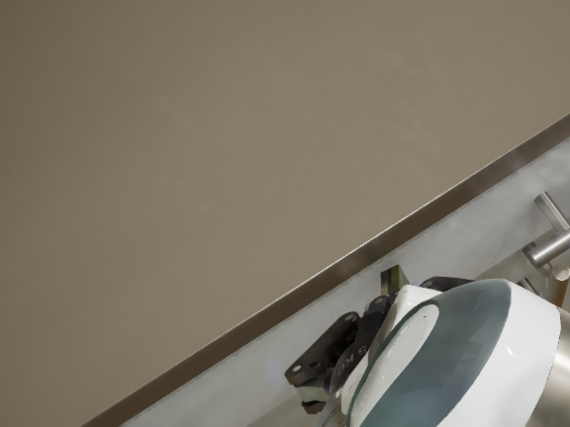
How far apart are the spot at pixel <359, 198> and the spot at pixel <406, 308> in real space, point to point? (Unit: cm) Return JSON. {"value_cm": 16.8}
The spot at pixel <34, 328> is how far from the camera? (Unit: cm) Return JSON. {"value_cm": 118.8}
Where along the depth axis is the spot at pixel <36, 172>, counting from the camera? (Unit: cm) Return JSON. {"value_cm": 121.9}
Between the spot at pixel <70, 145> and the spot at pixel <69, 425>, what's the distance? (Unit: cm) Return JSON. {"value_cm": 16.0}
